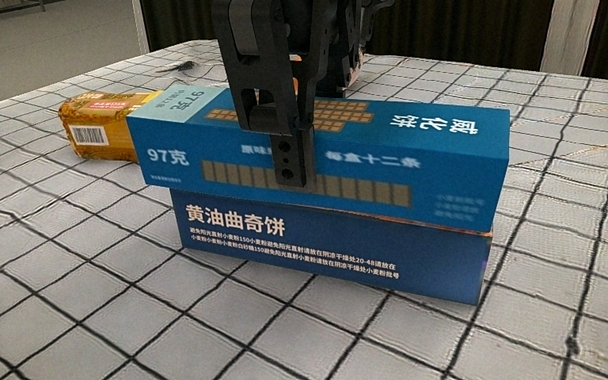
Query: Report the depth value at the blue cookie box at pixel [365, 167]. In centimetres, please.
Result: 23.7 cm
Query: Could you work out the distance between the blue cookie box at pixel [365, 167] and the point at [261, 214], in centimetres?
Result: 8.5 cm
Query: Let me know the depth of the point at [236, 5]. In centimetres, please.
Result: 17.5 cm
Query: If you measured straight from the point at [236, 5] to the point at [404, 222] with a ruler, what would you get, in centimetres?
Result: 14.5 cm
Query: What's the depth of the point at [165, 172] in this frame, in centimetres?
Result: 28.5 cm
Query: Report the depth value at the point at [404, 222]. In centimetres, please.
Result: 26.0 cm
